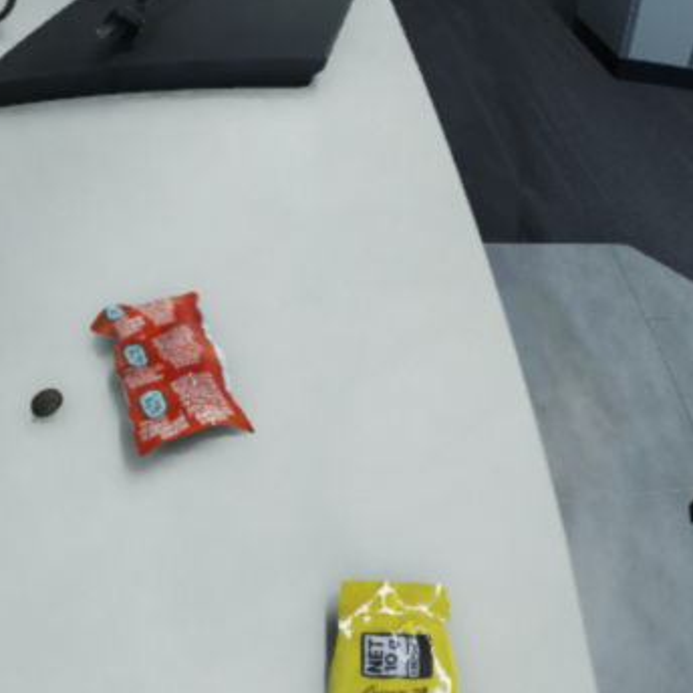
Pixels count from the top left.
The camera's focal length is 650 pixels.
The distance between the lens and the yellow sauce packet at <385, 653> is 13.8 centimetres.
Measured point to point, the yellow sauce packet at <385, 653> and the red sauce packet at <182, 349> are 11.0 centimetres apart.
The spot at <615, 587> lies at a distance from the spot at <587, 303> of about 70.5 centimetres.
